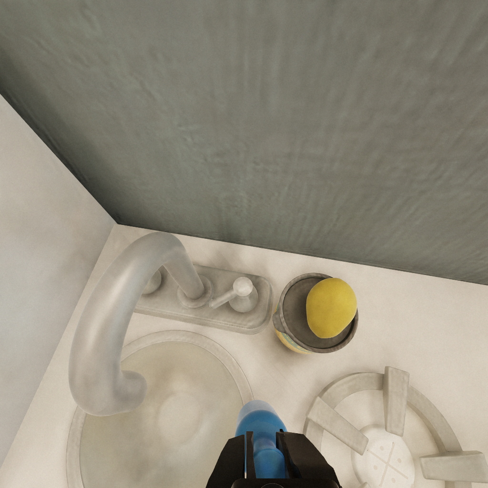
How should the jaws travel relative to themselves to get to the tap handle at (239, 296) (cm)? Left by 1.4 cm, up by 6.5 cm and forward by 9.0 cm
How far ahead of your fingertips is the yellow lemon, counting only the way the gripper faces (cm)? Roughly 4.7 cm
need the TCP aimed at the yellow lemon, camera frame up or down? Up
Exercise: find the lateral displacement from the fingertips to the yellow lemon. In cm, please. Right by 5.0 cm
